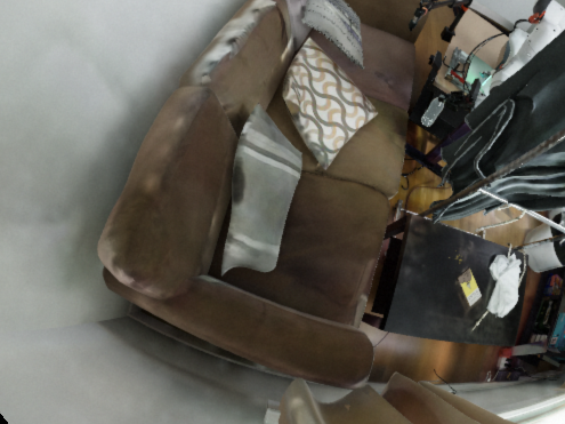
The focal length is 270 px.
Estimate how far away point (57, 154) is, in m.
0.558
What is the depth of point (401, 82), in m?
1.487
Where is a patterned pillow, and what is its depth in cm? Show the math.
Location: (328, 106)
Endpoints: (286, 72), (351, 136)
Size in the image = √((351 − 286)² + (136 − 72)²) = 91 px
True size ≈ 42.1 cm
Depth = focal length × true size / size in the image = 270 × 42.1 / 91 = 124.9 cm
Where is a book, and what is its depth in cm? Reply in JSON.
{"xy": [471, 288], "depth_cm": 106.8}
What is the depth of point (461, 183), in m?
1.020
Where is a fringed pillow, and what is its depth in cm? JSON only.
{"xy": [328, 21], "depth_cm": 124.9}
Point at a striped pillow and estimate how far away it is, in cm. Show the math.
Location: (267, 160)
Endpoints: (255, 269), (272, 121)
Size in the image = √((272 − 255)² + (269 − 121)²) = 149 px
True size ≈ 58.0 cm
Depth = focal length × true size / size in the image = 270 × 58.0 / 149 = 105.1 cm
